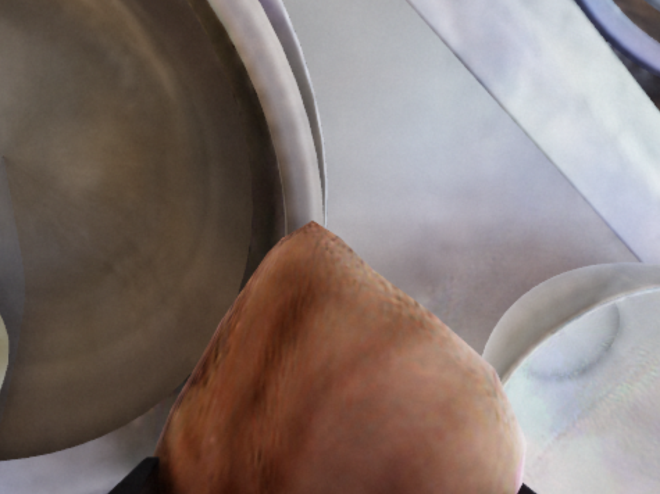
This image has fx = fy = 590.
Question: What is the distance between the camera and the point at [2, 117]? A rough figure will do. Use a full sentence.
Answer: The estimated depth of the point at [2, 117] from the camera is 9 inches.

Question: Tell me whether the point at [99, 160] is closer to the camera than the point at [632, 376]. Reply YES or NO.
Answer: YES

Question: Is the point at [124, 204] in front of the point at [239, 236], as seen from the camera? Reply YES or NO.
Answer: NO

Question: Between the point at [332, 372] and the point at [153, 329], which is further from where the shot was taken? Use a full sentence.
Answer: Ranking the point at [153, 329] and the point at [332, 372] by depth, the farther comes out as the point at [153, 329].

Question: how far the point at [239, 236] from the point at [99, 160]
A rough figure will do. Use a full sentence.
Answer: The distance from the point at [239, 236] to the point at [99, 160] is 3 inches.

